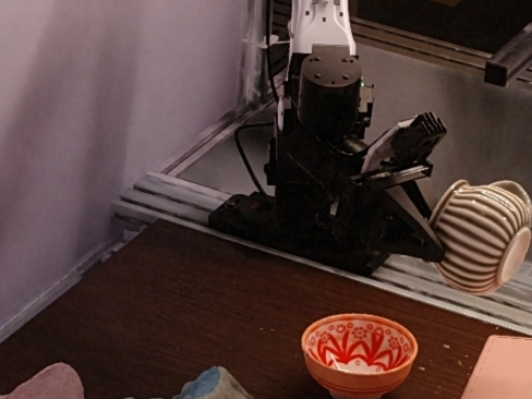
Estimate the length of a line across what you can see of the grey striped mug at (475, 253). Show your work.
Actual size ≈ 10.1 cm
Endpoints: (469, 293), (486, 185)
Size in the image = √((486 - 469)² + (293 - 185)²) = 109 px
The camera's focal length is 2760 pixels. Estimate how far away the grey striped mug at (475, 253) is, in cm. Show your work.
Depth = focal length × actual size / size in the image = 2760 × 10.1 / 109 = 255.7 cm
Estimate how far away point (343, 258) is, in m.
2.98
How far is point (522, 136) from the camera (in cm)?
326.0
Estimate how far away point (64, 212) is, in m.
3.00
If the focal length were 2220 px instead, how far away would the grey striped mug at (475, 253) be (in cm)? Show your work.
Depth = focal length × actual size / size in the image = 2220 × 10.1 / 109 = 205.7 cm
